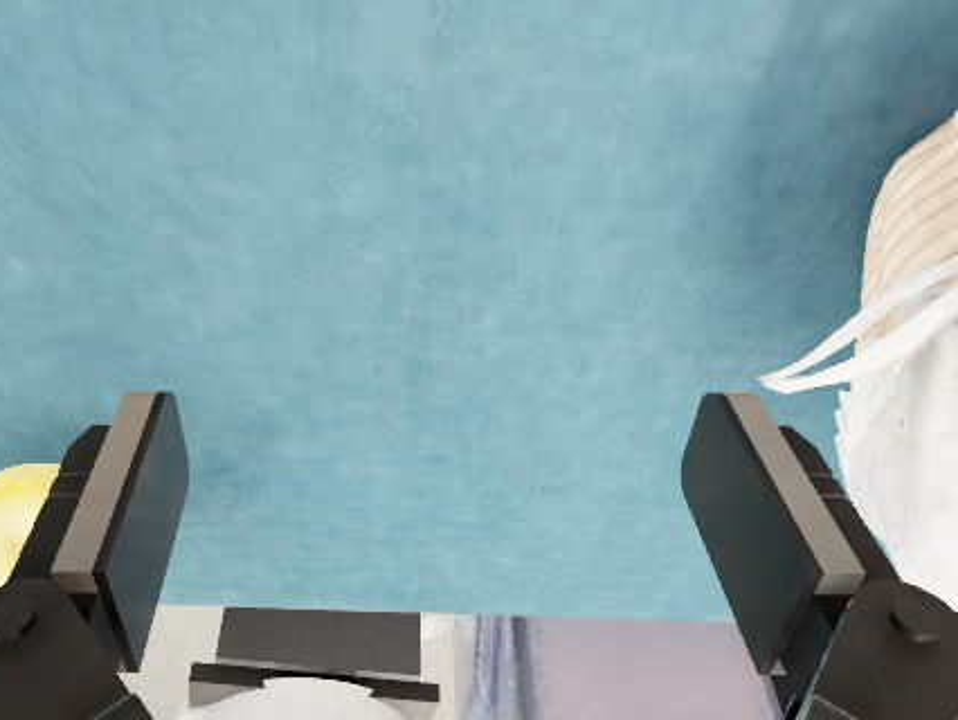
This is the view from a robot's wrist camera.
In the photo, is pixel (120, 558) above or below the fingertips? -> below
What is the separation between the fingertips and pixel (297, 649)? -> roughly 17.5in
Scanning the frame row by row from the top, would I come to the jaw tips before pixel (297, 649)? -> yes
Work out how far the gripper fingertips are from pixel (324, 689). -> roughly 17.3in
